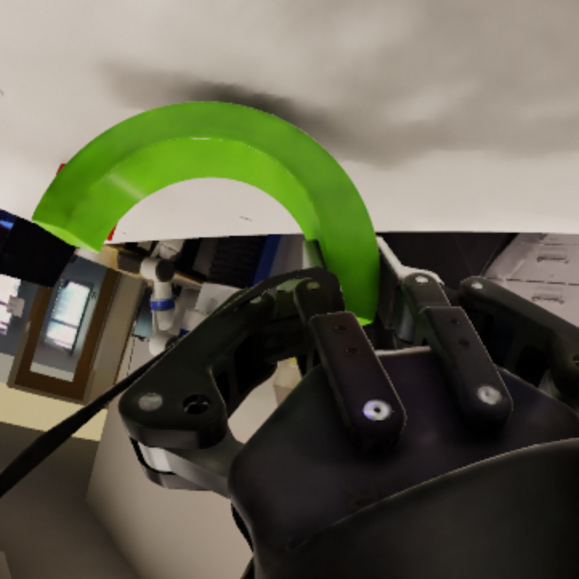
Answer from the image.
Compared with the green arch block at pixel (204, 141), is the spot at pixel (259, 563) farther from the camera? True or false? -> False
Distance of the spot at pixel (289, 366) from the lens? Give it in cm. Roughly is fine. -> Approx. 204cm
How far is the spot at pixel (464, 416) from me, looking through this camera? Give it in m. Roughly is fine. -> Approx. 0.08m
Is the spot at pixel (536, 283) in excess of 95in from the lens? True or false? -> False
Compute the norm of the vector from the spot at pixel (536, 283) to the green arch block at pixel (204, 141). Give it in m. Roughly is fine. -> Approx. 1.42m
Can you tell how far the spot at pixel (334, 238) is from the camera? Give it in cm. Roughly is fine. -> Approx. 15cm
